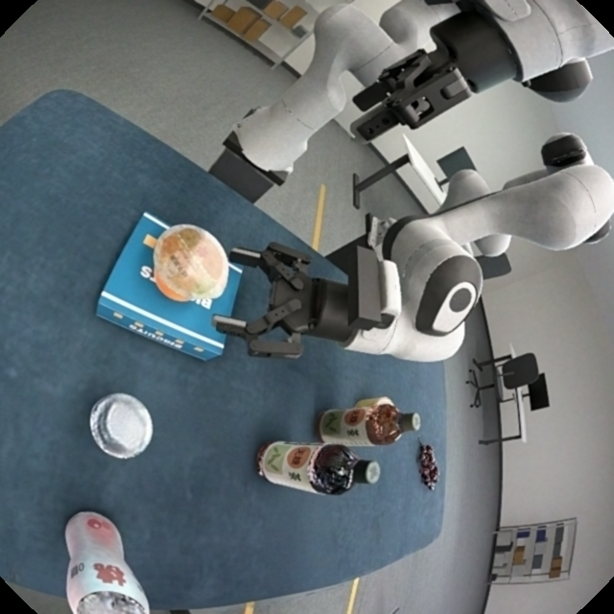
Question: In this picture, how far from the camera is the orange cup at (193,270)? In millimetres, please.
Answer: Around 280 mm.

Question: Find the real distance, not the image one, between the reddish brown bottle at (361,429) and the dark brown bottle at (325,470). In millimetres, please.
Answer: The distance is about 128 mm.

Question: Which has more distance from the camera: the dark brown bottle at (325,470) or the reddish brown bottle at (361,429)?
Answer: The reddish brown bottle.

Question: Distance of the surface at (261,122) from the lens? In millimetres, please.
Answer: 499 mm, roughly.

